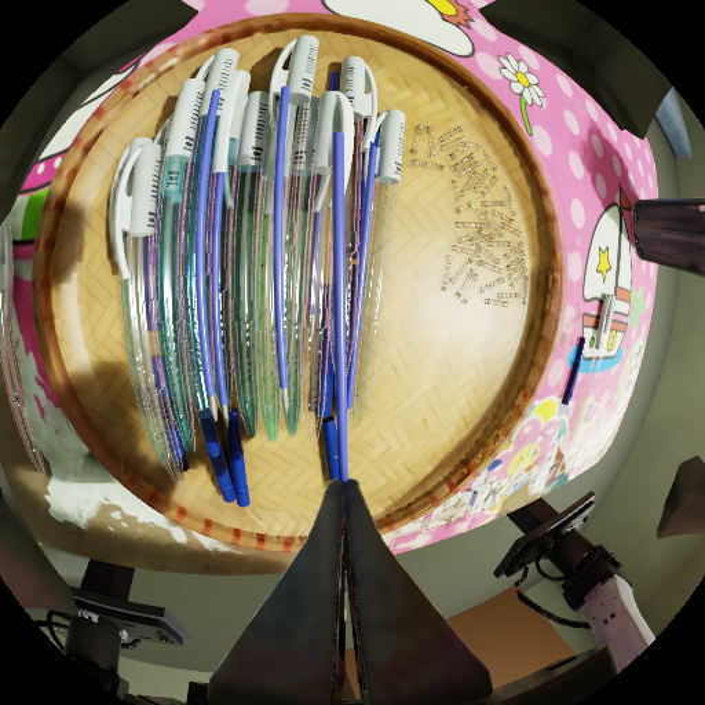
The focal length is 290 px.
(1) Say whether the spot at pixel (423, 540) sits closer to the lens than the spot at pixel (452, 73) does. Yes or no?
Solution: No
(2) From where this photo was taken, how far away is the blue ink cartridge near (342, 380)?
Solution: 7.7 cm
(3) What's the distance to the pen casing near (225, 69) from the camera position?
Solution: 5.9 cm
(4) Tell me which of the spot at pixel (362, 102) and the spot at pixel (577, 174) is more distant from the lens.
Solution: The spot at pixel (577, 174)
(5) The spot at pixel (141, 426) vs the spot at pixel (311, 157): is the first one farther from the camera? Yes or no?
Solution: Yes
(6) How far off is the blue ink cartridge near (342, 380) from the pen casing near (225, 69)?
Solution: 11.8 cm
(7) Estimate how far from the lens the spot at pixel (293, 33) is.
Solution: 6.5 cm
